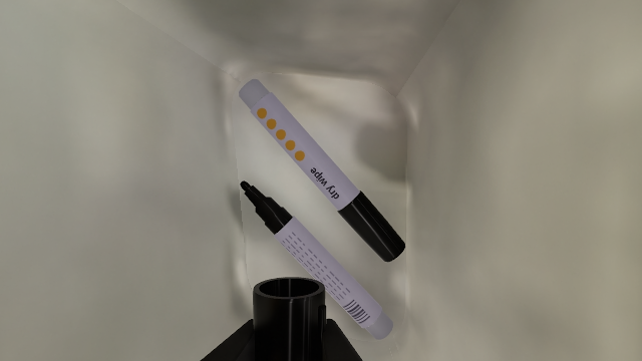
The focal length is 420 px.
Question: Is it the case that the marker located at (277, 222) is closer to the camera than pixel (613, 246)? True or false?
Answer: false

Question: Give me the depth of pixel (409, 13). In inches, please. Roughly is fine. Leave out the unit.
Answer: 6

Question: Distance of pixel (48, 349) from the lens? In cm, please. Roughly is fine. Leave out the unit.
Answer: 12

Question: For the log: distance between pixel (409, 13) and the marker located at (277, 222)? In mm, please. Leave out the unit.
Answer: 129

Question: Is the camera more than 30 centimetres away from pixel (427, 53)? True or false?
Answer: false

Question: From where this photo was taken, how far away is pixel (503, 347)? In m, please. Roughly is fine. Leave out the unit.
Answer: 0.12

